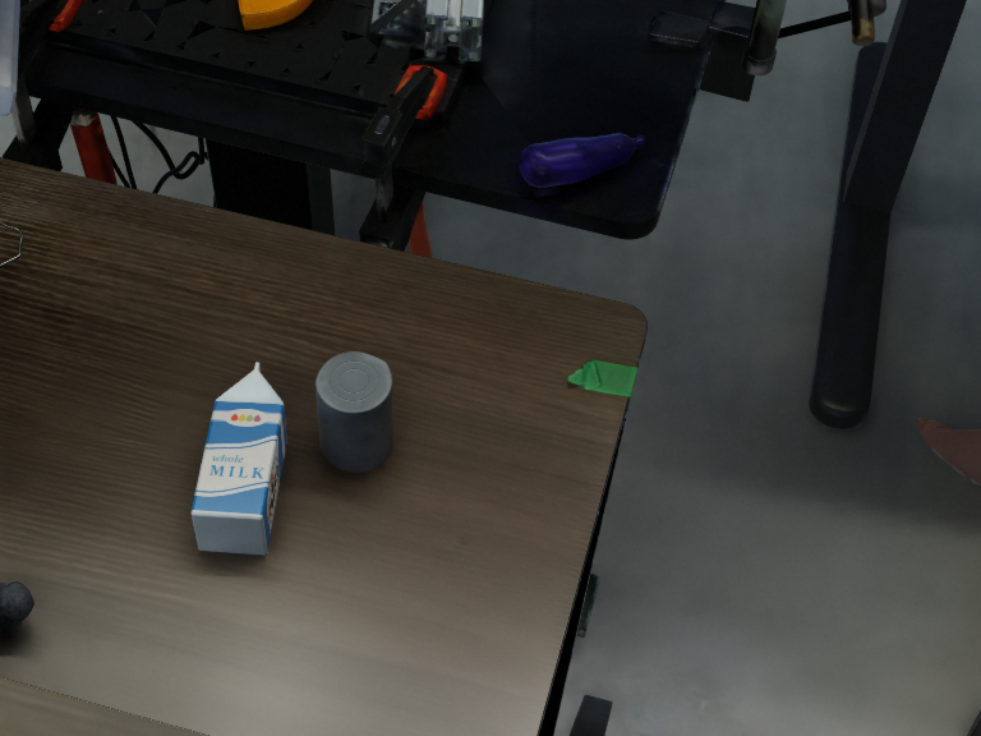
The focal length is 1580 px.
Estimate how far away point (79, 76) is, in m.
1.079
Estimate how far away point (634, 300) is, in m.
1.915
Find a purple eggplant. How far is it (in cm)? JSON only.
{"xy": [577, 157], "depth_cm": 101.0}
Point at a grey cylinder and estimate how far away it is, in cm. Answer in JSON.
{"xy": [367, 441], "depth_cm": 89.5}
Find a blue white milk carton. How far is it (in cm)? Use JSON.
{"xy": [226, 500], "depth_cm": 85.8}
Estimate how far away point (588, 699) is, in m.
1.568
